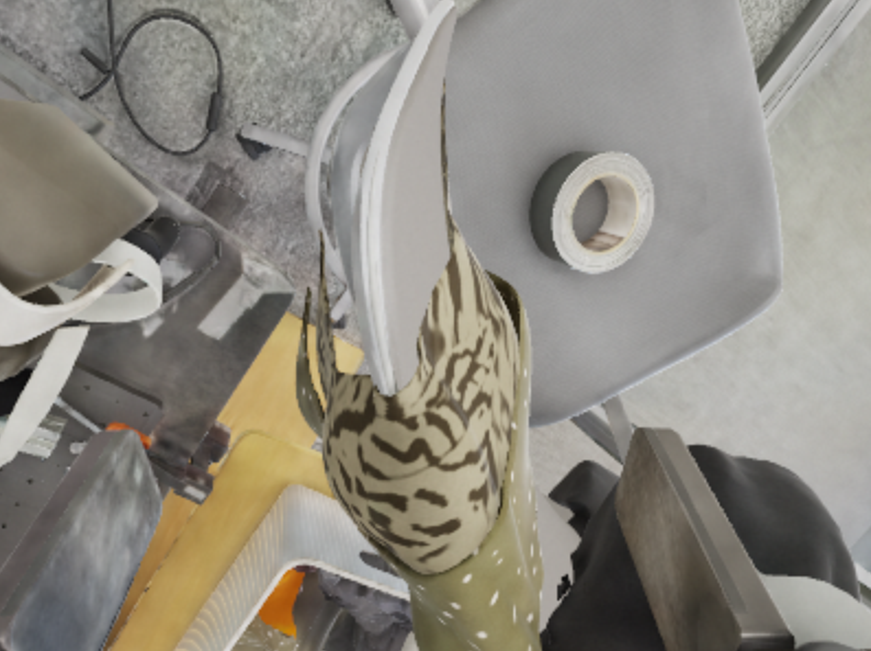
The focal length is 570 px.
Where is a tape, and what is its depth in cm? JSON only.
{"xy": [580, 174], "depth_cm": 55.8}
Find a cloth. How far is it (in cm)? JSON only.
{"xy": [453, 426], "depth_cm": 18.9}
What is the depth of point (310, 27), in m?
1.161
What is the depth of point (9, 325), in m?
0.272
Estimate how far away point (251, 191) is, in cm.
123.8
